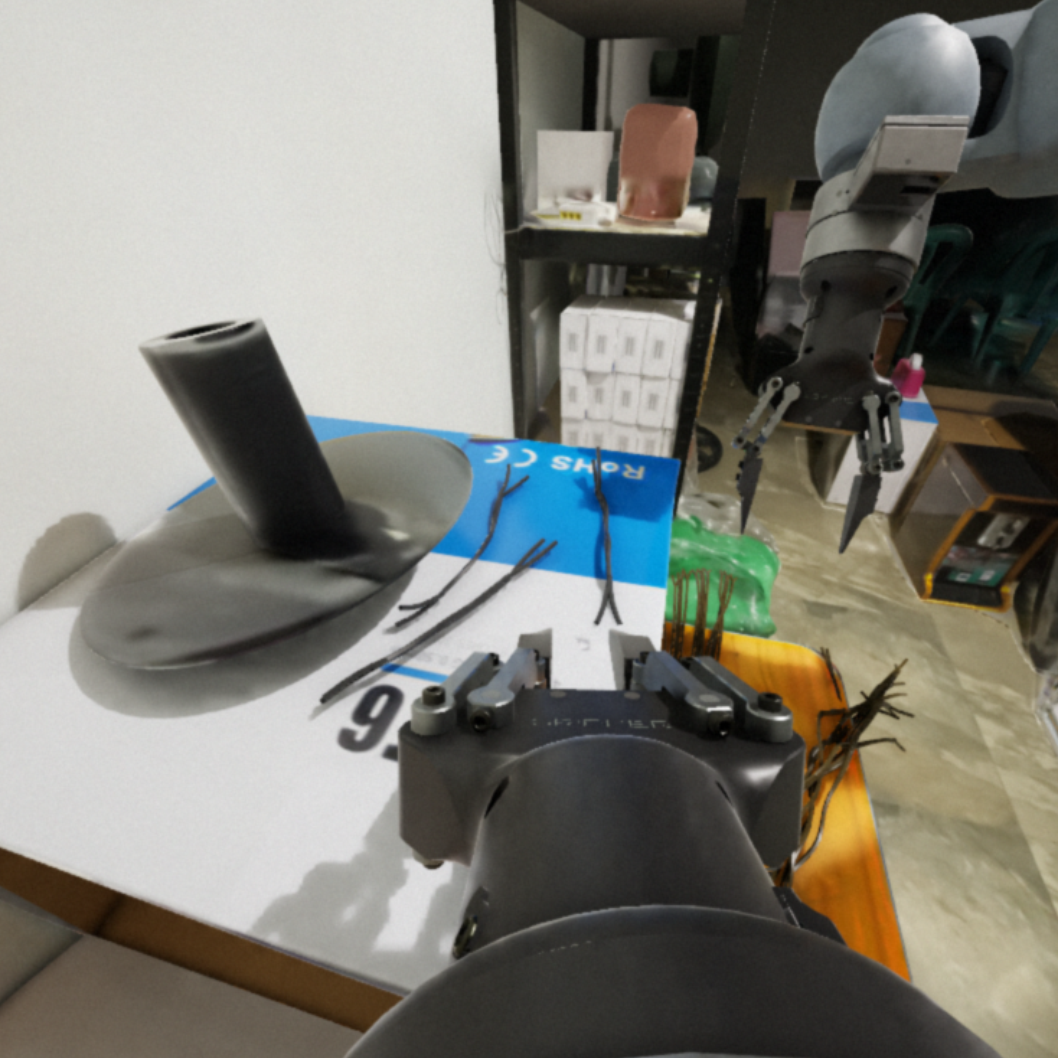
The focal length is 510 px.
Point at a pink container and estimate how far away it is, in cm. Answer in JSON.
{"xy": [642, 159], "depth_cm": 90.5}
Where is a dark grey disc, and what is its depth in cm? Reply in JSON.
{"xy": [349, 538], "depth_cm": 29.5}
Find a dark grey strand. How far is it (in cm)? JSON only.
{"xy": [503, 581], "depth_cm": 31.2}
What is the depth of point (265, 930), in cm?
18.1
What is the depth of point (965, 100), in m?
0.313
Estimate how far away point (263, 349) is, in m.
0.263
